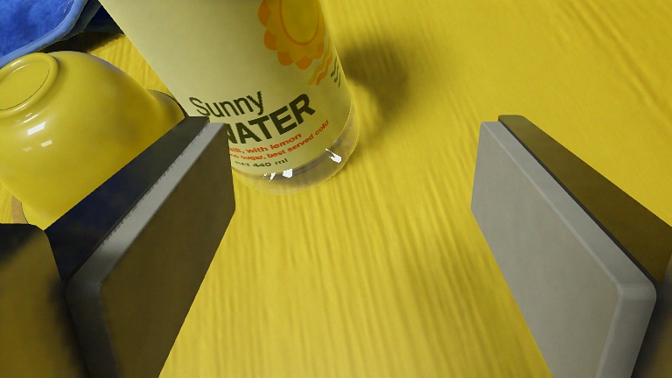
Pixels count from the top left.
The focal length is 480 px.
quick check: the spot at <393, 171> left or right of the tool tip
right

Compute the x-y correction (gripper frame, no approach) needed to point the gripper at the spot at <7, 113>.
left by 13.1 cm, down by 1.8 cm

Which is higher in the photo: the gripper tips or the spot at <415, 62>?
the spot at <415, 62>

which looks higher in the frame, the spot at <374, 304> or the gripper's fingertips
the gripper's fingertips

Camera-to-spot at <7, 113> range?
18.4 cm

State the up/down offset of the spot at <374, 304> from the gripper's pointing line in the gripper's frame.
down by 7.7 cm

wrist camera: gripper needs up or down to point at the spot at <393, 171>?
down

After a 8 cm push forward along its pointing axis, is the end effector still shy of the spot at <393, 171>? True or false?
true

